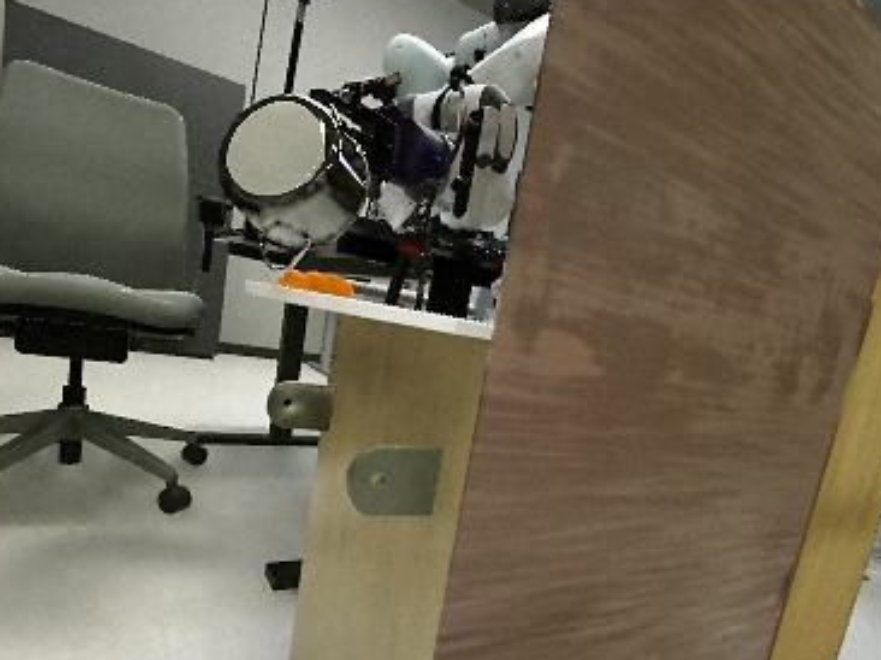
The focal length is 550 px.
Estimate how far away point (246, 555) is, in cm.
117.5
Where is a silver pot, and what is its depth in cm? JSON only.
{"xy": [261, 152], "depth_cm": 48.0}
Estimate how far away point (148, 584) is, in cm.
100.1
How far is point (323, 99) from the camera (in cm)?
54.0
